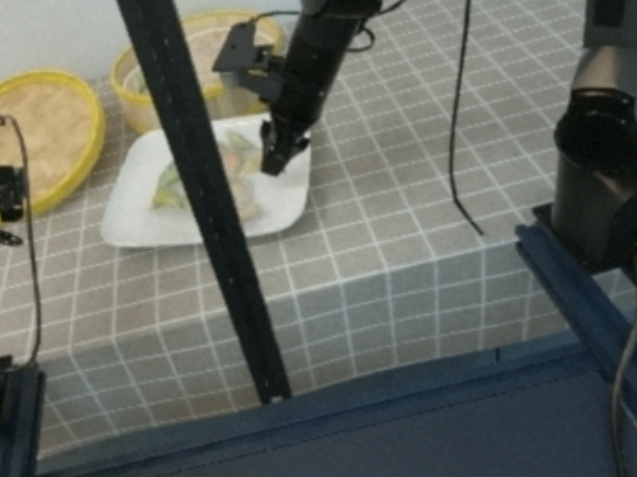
distance the spot at (x=229, y=43) and the spot at (x=190, y=309)
Report lengths in cm. Tell me briefly. ~28.2 centimetres
How far away from the viewer does the spot at (x=190, y=309) sit, in cm? Tell me briefly. Estimated at 68.6 centimetres.
I need the actual distance from the spot at (x=403, y=281) to the spot at (x=513, y=242), not the on-screen one. Report lengths in cm. Tell me briefly. Estimated: 11.4 centimetres.
Need depth of the spot at (x=223, y=23) from the camera. Report lengths in cm. Tell me briefly. Looks like 108.1 centimetres.
What's the distance to the spot at (x=229, y=43) from the camera position, in cm? Tell me briefly. About 67.5 centimetres from the camera.
